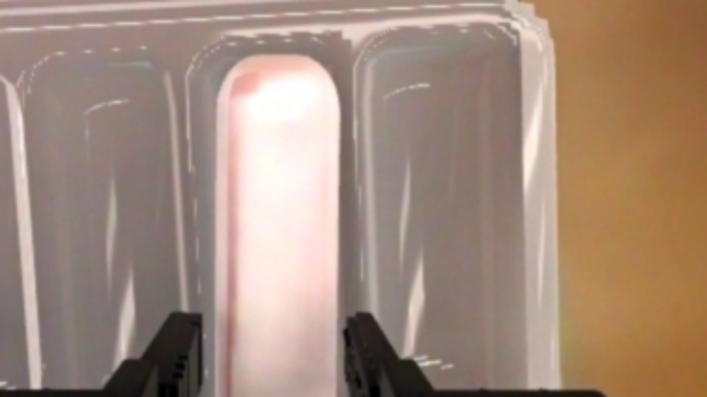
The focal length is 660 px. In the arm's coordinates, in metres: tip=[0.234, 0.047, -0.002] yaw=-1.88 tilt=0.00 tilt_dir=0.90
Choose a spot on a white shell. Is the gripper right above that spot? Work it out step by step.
White shell: pixel (260, 203)
Going straight down, the gripper lands at: (271, 334)
Gap right in the picture: about -0.002 m
Gap up in the picture: about 0.032 m
Picture right, in the arm's axes = (cos(yaw), sin(yaw)) = (cos(-1.88), sin(-1.88)) = (-0.304, -0.953)
Picture up, in the arm's axes = (-sin(yaw), cos(yaw)) = (0.953, -0.304)
Move = gap right * picture right + gap up * picture up = -0.002 * (-0.304, -0.953) + 0.032 * (0.953, -0.304) = (0.031, -0.008) m
New position = tip + move = (0.234, 0.047) + (0.031, -0.008) = (0.265, 0.039) m
Length of the move = sqrt(0.031^2 + (-0.008)^2) = 0.032 m
Lined up (within 0.02 m)? 0.032 >= 0.02, so no
